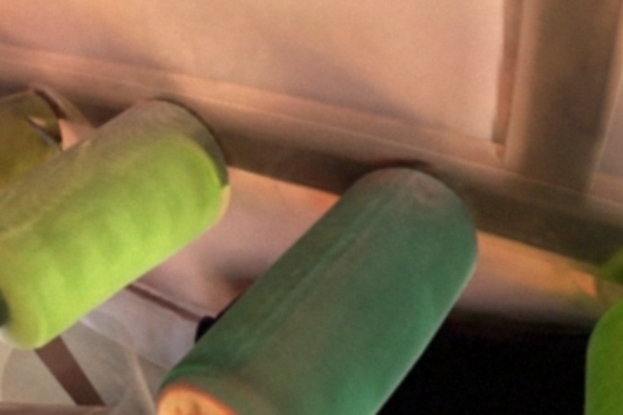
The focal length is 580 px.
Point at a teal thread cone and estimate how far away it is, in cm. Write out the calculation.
Pixel: (342, 299)
Edge pixels: (255, 281), (382, 402)
Size in pixels = sqrt((382 - 255)**2 + (402 - 281)**2) = 175 px
Real size ~ 4.6 cm
Depth = focal length * real size / size in pixels = 580 * 4.6 / 175 = 15.2 cm
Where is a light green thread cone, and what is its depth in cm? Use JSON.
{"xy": [69, 261], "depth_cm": 19.0}
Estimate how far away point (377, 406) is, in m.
0.14
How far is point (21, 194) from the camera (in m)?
0.20
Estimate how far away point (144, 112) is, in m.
0.25
